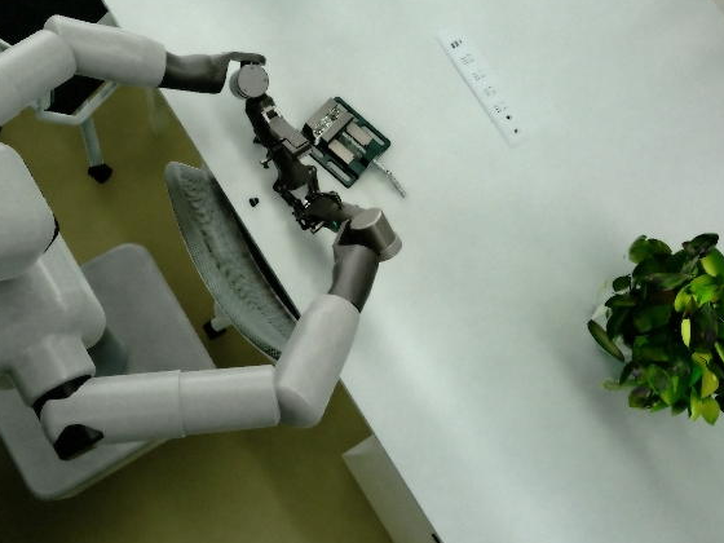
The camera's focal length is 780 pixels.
how far between the bench vise at pixel (345, 159) and the spot at (477, 534)

Around 0.76 meters, point to point.

Identify the one closer to the camera: the green potted plant at pixel (681, 292) or the white power socket strip at pixel (475, 67).

The green potted plant is closer.

Please tell me the depth of the bench vise at pixel (345, 159) as seen from the camera.

The depth is 1.56 meters.

Estimate how far from the lens the spot at (445, 379) is.

It's about 1.51 meters away.

Give me the depth of the spot at (578, 238).

1.62 meters, roughly.

What distance separates the spot at (336, 73) from the camera?

I'd estimate 1.63 meters.

Please estimate how far the green potted plant at pixel (681, 292) lies from the white power socket strip at pixel (475, 67).

About 0.64 meters apart.

